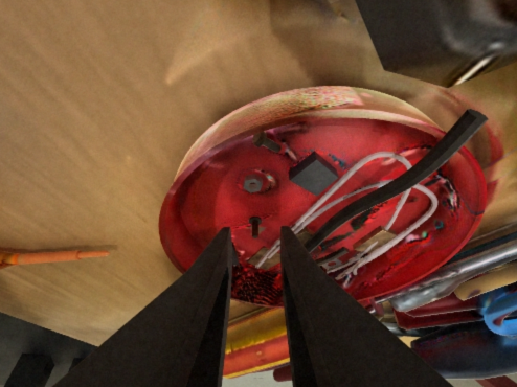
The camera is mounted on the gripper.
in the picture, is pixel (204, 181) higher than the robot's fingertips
yes

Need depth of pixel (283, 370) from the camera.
about 27.6 cm

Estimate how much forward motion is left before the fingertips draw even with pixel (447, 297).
about 1.5 cm

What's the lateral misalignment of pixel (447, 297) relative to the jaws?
10.9 cm right

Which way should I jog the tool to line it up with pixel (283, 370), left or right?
right

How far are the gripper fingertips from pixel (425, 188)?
about 6.7 cm

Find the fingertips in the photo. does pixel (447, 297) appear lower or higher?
lower

